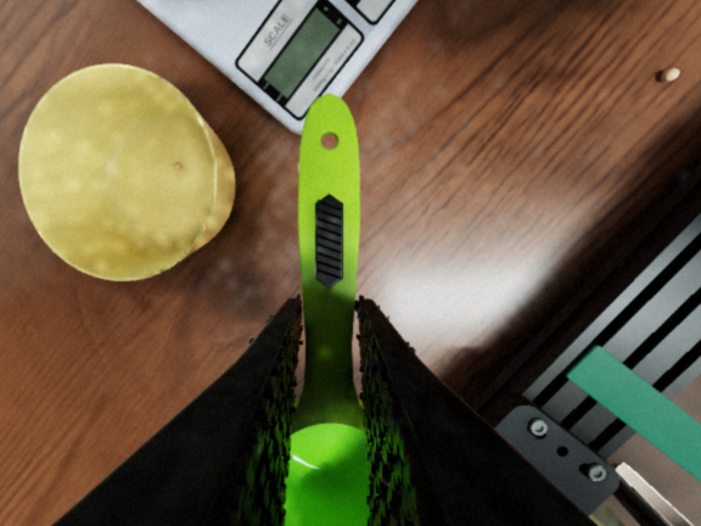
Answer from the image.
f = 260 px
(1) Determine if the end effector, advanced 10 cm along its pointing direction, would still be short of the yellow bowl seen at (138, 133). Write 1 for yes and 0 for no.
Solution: 1
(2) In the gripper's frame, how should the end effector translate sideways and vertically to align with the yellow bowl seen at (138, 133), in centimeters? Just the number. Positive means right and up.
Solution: [-13.9, 3.5]
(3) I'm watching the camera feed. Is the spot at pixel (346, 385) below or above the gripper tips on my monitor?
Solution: below
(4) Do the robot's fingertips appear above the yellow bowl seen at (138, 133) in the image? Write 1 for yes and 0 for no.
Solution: 0
